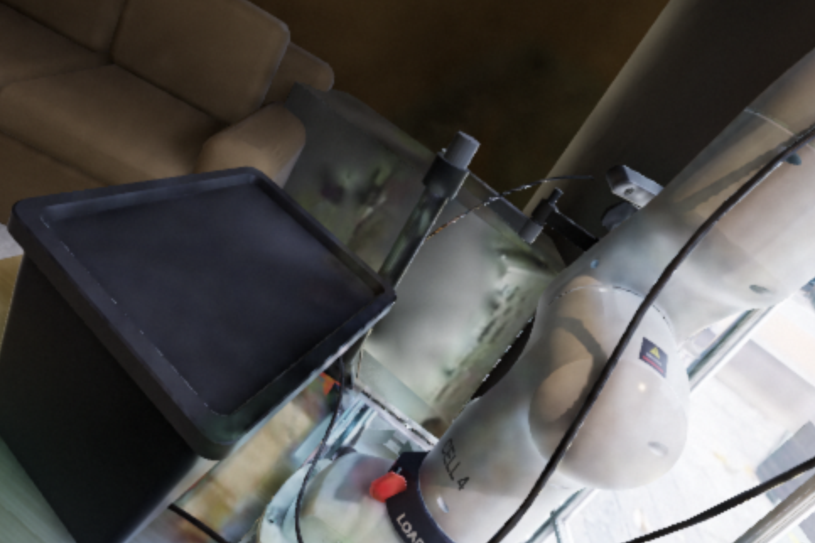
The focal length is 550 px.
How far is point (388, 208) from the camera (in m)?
2.08
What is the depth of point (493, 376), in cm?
212.5
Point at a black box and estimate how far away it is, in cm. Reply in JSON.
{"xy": [113, 425], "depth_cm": 44.4}
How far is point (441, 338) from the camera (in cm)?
208.1
